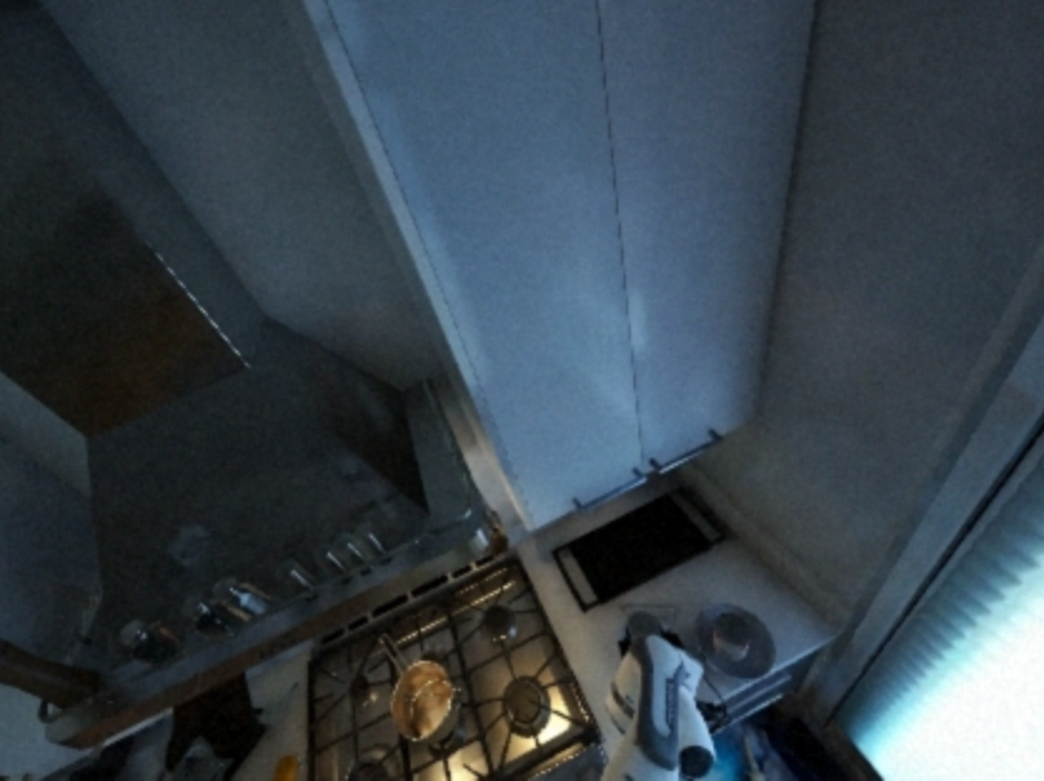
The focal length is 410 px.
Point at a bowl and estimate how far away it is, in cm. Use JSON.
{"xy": [759, 652], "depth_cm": 107.1}
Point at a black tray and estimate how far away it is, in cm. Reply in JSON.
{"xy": [609, 566], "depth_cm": 133.1}
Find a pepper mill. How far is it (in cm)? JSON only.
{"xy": [1, 669], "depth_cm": 57.6}
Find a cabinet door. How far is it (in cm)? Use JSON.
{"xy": [549, 249], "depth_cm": 61.7}
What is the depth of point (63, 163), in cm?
48.2
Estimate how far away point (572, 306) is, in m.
0.683
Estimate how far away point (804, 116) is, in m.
0.624
